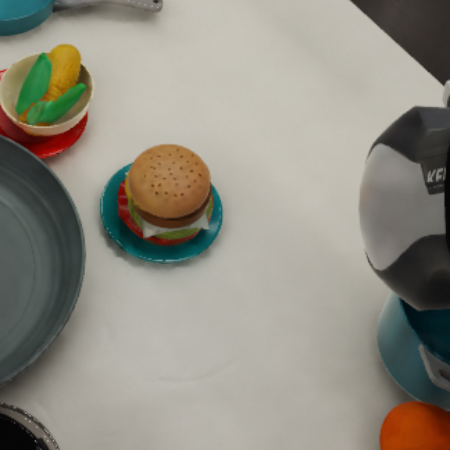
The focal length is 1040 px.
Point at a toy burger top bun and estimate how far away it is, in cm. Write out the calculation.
Location: (168, 170)
Opposite edges: (127, 181), (209, 181)
Span in the image = 209 - 127 = 82 px
Physical span ~ 6.4 cm
Distance = focal length * physical span / span in the image = 1040 * 6.4 / 82 = 81.2 cm
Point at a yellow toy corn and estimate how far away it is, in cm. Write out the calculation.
Location: (59, 74)
Opposite edges: (27, 124), (77, 49)
Span in the image = sqrt((77 - 27)**2 + (124 - 49)**2) = 90 px
Physical span ~ 7.8 cm
Distance = focal length * physical span / span in the image = 1040 * 7.8 / 90 = 90.1 cm
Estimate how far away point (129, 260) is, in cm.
84.1
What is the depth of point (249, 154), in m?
0.91
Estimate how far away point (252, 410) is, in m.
0.78
